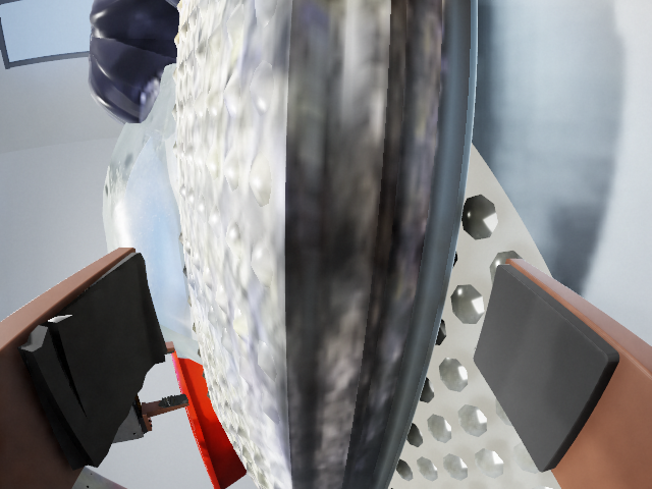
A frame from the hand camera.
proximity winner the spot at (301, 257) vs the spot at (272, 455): spot at (301, 257)
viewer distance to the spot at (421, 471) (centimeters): 12
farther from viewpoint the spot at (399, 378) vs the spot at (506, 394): spot at (399, 378)
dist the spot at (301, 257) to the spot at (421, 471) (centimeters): 12
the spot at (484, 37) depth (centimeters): 8
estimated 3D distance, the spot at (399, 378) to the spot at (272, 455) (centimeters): 5
